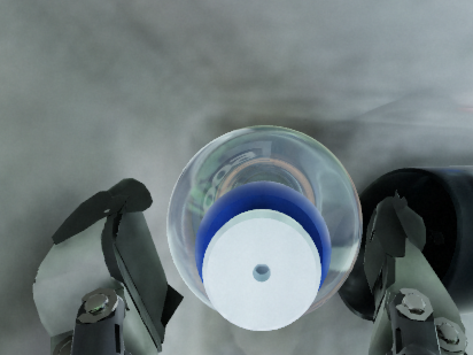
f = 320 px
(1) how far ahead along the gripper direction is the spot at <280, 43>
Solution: About 3.5 cm along the axis.
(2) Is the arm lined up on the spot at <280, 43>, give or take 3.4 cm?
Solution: nope
